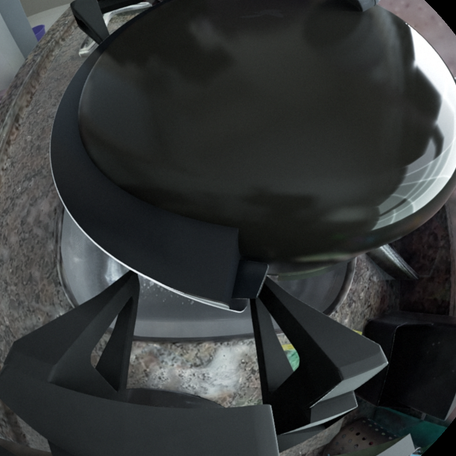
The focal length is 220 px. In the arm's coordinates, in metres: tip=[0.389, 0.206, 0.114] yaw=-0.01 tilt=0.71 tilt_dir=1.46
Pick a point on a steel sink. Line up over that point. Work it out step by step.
Steel sink: at (55, 250)
Spot straight below the gripper: (188, 275)
Gap right in the picture ~ -0.128 m
Gap up in the picture ~ 0.014 m
Picture right, in the arm's axes = (cos(yaw), sin(yaw)) = (cos(-0.01), sin(-0.01)) = (1.000, -0.010)
Picture up, in the arm's axes = (-sin(yaw), cos(yaw)) = (0.010, 1.000)
Move = gap right * picture right + gap up * picture up = -0.128 * (1.000, -0.010) + 0.014 * (0.010, 1.000) = (-0.128, 0.015) m
Goal = tip + move = (0.389, 0.206) + (-0.128, 0.015) = (0.261, 0.221) m
Distance to move = sqrt((-0.128)**2 + 0.015**2) = 0.129 m
Lined up already (within 0.02 m)? 0.129 >= 0.02, so no
